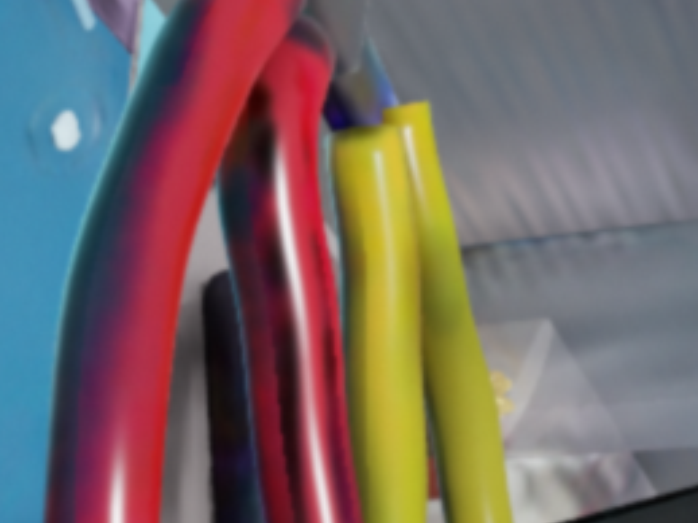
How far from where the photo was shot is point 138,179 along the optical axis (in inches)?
5.34

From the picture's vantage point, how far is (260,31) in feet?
0.509

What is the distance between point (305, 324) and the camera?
0.528 feet

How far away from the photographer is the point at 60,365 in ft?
0.418

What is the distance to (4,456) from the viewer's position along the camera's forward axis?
0.422m

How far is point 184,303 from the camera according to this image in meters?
0.535

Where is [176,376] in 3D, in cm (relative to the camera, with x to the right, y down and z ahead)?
(-5.0, 3.3, 52.3)

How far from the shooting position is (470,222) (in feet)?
2.175

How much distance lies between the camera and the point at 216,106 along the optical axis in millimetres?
144

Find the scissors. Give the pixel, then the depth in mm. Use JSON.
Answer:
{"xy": [251, 130], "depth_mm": 162}

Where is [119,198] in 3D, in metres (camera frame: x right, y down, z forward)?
(-0.017, -0.005, 0.134)

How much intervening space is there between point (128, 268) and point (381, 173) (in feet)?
0.212

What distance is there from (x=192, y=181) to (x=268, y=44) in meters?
0.023
